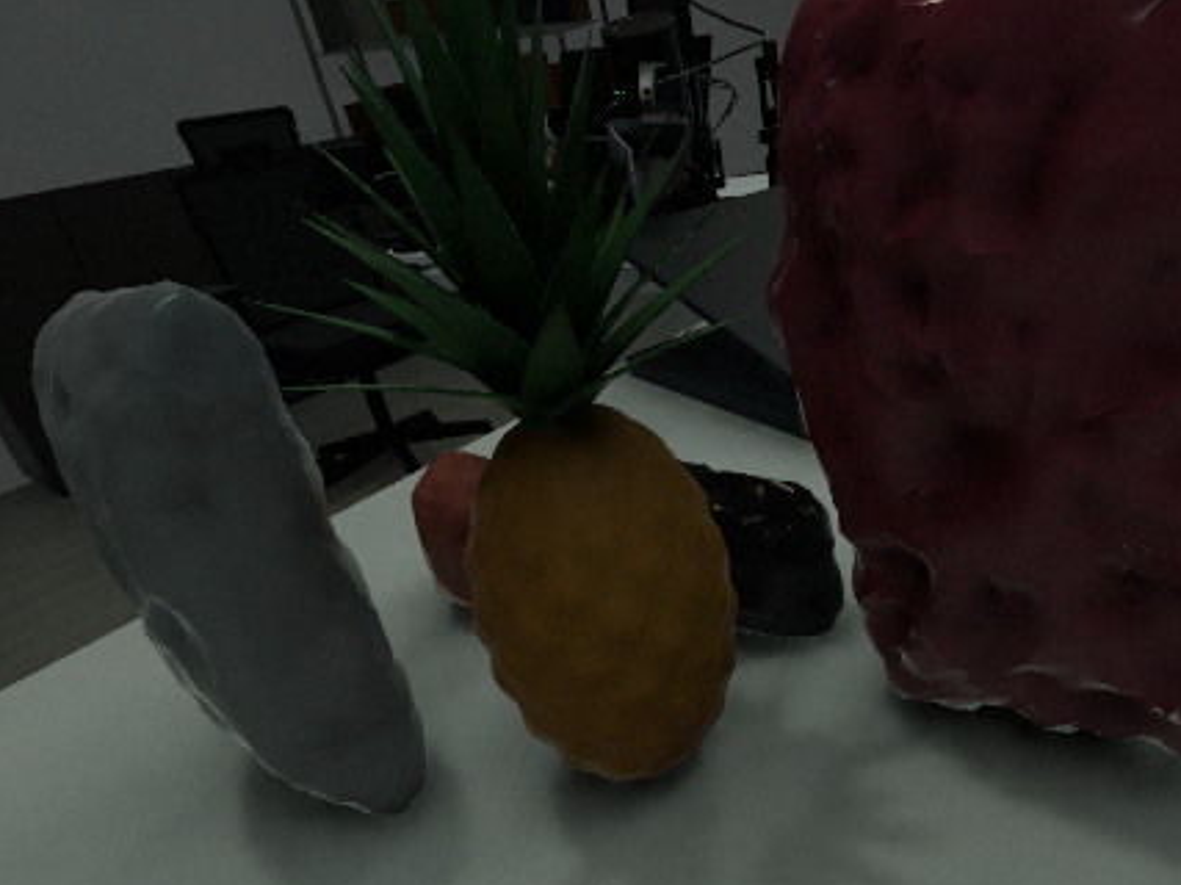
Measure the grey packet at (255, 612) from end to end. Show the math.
True span ≈ 15.6 cm
Endpoints: (108, 293), (344, 804)
Span in the image = √((344 - 108)² + (804 - 293)²) = 563 px
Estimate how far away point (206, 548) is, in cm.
20.2
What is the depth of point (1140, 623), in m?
0.186
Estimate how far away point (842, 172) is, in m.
0.179
